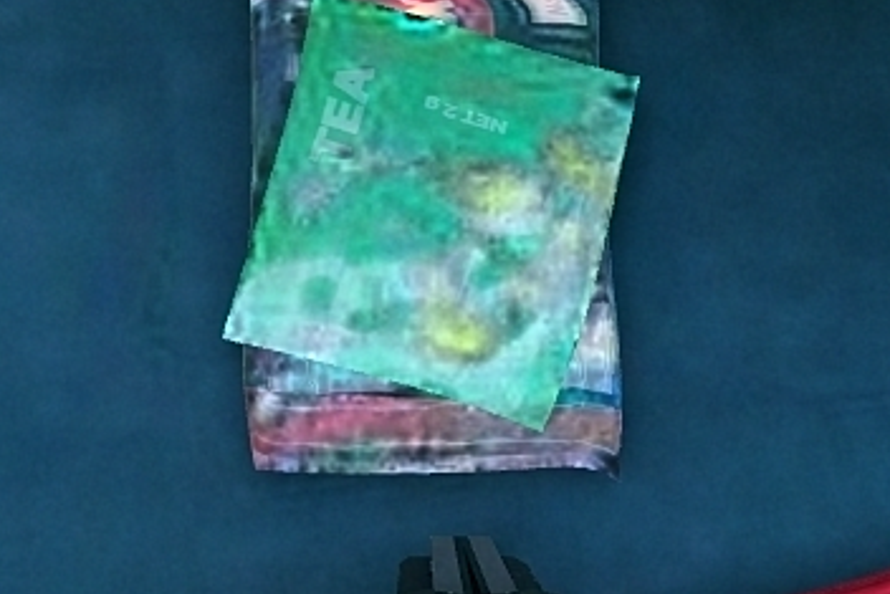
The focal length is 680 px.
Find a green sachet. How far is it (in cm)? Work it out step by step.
Position in the image: (484, 281)
Endpoints: (390, 378), (482, 33)
Span in the image = √((482 - 390)² + (378 - 33)²) = 357 px
Real span ≈ 9.7 cm
Depth = focal length × real span / span in the image = 680 × 9.7 / 357 = 18.5 cm
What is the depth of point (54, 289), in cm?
19.9
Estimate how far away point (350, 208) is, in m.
0.179
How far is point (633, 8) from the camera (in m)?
0.203
